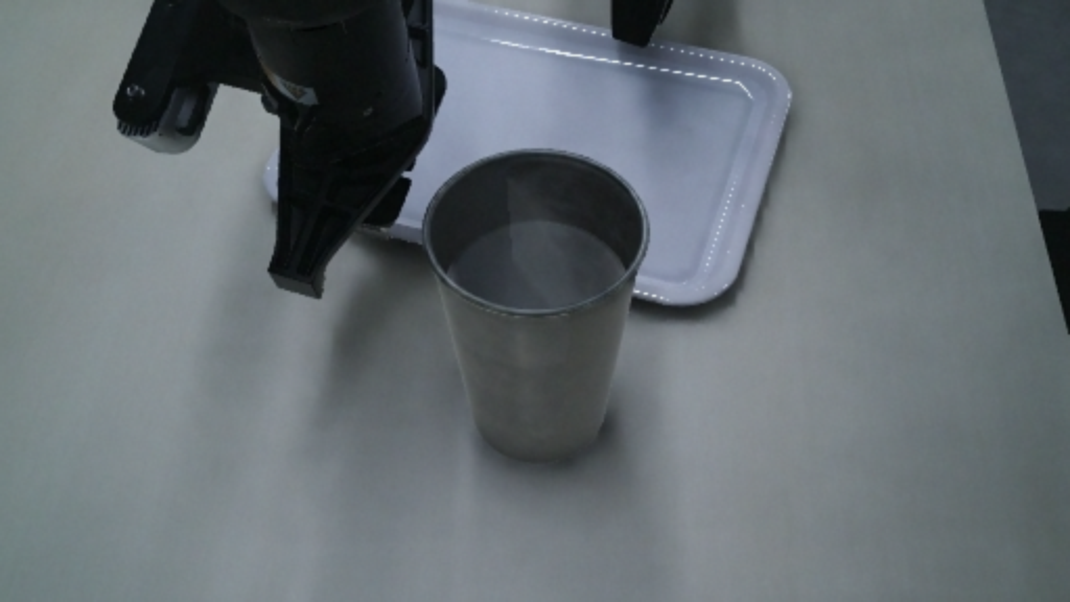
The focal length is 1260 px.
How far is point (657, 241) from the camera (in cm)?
65.1
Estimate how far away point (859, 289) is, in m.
0.63
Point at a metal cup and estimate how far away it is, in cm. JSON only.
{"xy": [540, 377], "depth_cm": 50.3}
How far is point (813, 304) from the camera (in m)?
0.63
